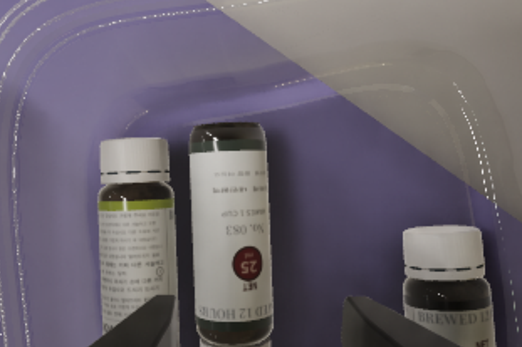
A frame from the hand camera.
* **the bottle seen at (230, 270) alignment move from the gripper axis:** left by 0.4 centimetres, down by 1.1 centimetres
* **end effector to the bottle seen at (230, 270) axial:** 4.7 centimetres
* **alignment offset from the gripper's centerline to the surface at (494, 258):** right by 8.1 centimetres, down by 1.5 centimetres
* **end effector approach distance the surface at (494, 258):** 6.6 centimetres
